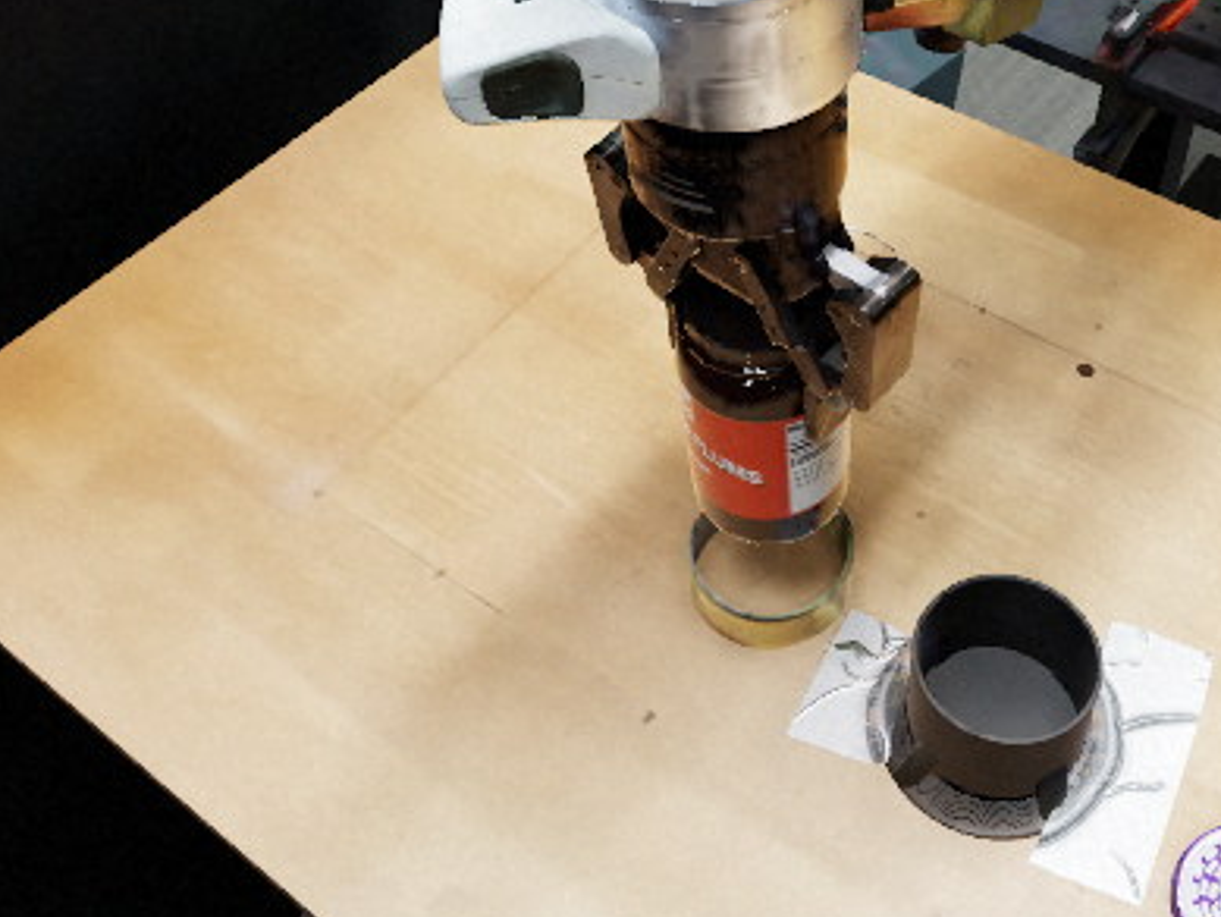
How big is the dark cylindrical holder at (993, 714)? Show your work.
True size: about 11.2 cm
Edges: (969, 835), (1026, 578)
Size in pixels = sqrt((1026 - 969)^2 + (835 - 578)^2) = 263 px
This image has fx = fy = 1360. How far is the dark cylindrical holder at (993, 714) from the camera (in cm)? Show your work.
Distance from the camera = focal length * true size / size in pixels = 1360 * 11.2 / 263 = 57.9 cm
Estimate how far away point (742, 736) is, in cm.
61.8
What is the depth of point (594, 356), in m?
0.767
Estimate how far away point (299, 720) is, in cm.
62.9
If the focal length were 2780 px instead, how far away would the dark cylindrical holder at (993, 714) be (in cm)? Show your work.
Distance from the camera = focal length * true size / size in pixels = 2780 * 11.2 / 263 = 118.4 cm
